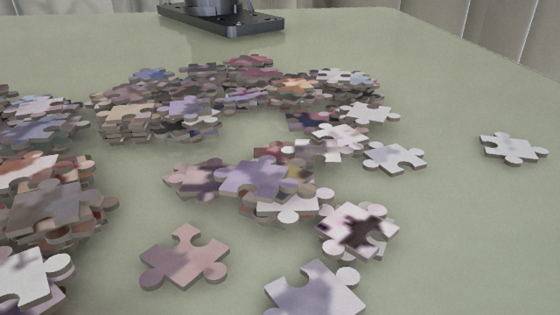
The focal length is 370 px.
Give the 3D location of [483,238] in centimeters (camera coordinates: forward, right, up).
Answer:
(10.8, 6.0, -2.4)

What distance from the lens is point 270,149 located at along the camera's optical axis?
5.86 inches

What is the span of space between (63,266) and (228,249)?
4.0 cm

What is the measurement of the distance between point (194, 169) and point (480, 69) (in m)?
0.219

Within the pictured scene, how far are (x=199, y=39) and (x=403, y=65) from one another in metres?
0.192

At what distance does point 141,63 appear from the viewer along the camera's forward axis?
0.918 feet

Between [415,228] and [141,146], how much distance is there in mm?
117

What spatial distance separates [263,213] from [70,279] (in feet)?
0.169

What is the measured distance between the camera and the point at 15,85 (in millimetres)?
238

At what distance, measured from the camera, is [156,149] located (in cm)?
16.0

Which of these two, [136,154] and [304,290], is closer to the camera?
[304,290]

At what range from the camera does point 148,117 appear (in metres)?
0.159

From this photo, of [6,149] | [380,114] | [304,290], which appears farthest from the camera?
[380,114]

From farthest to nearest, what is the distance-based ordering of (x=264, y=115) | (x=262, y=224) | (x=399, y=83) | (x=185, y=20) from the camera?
1. (x=185, y=20)
2. (x=399, y=83)
3. (x=264, y=115)
4. (x=262, y=224)

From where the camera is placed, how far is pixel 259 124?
18.0cm

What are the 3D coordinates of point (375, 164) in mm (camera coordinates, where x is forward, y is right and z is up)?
(141, 37, -3)

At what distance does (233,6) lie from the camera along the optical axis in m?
0.407

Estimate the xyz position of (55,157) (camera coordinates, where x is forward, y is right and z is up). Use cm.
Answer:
(12.9, -7.9, 0.0)

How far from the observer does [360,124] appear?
0.160m

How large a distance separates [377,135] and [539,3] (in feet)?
2.898

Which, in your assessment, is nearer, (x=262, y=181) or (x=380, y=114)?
(x=262, y=181)

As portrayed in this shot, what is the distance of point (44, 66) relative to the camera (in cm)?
27.5

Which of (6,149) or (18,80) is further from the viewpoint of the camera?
(18,80)
